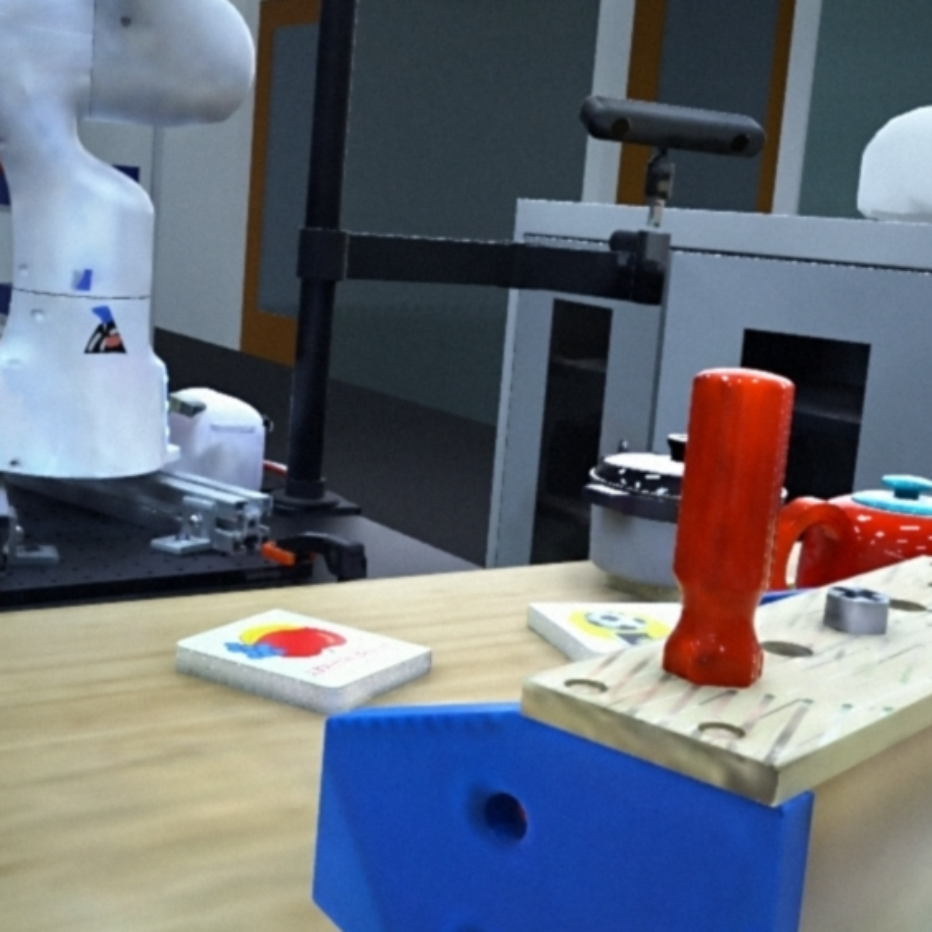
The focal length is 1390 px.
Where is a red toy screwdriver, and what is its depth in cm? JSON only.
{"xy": [737, 562], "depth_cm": 34.5}
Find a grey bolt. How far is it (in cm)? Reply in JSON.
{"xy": [855, 602], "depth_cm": 40.5}
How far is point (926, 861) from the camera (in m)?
0.375
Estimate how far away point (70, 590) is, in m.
1.008
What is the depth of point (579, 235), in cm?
231.4
